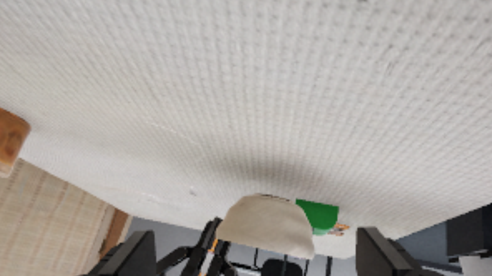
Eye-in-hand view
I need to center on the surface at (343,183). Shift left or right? Right, judging by the image.
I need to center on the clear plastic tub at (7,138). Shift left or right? Left, judging by the image.
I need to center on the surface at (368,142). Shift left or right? Right, judging by the image.
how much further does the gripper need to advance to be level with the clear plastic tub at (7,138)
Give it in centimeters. Around 24.9 cm to go.
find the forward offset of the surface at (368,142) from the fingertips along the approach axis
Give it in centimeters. 13.6 cm from the fingertips.
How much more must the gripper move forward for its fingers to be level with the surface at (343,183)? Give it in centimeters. That'd be 23.9 cm.
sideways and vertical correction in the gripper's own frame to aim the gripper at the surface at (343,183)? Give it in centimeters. The gripper should go 10.1 cm right and 3.9 cm down.
